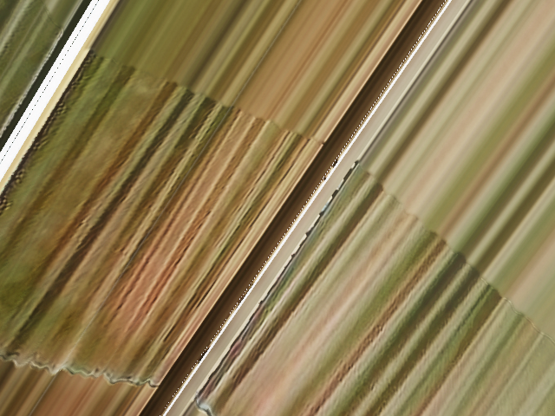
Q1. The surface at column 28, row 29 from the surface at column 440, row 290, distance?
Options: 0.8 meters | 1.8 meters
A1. 0.8 meters

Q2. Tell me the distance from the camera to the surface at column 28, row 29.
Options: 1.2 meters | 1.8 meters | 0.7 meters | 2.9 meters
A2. 2.9 meters

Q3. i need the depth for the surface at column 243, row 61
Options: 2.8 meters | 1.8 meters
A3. 2.8 meters

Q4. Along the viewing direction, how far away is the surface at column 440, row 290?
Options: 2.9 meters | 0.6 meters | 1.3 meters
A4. 2.9 meters

